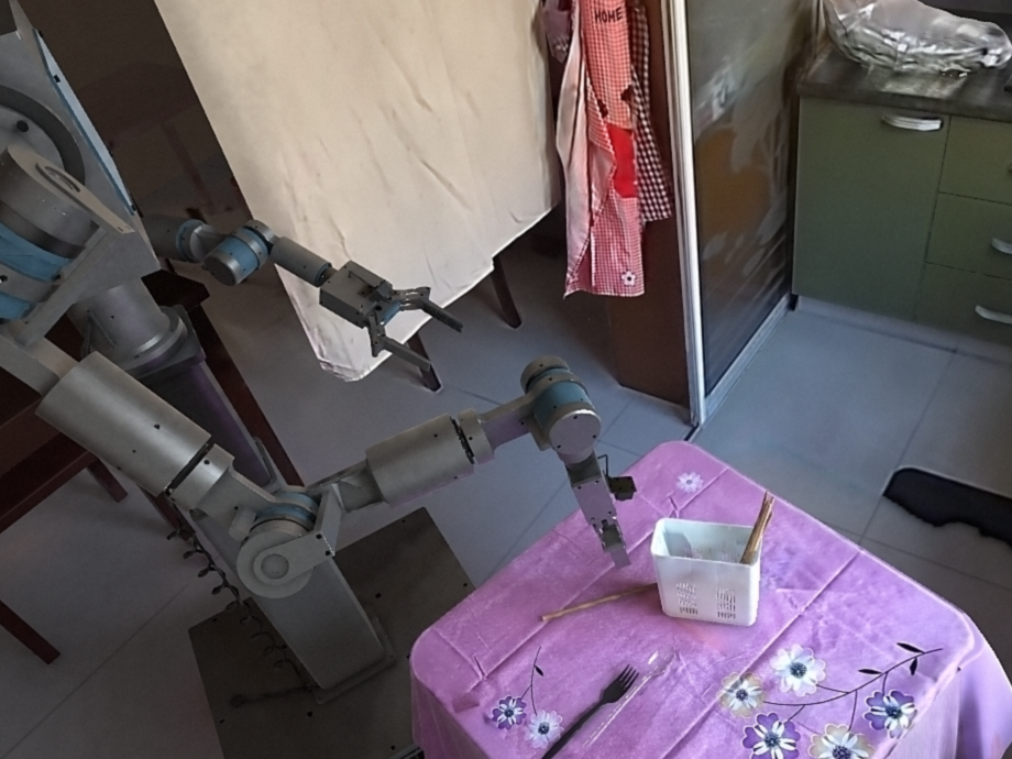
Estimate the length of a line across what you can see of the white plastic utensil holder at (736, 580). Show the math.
Real size ≈ 14.4 cm
Edges: (654, 566), (758, 576)
Apparent size = sqrt((758 - 654)^2 + (576 - 566)^2) = 104 px
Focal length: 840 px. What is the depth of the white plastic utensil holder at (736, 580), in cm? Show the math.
Depth = focal length * real size / apparent size = 840 * 14.4 / 104 = 116.3 cm
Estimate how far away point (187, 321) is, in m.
1.224
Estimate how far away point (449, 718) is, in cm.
122.4
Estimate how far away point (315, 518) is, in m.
0.825
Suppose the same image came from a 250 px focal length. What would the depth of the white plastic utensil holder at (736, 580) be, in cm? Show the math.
Depth = focal length * real size / apparent size = 250 * 14.4 / 104 = 34.6 cm
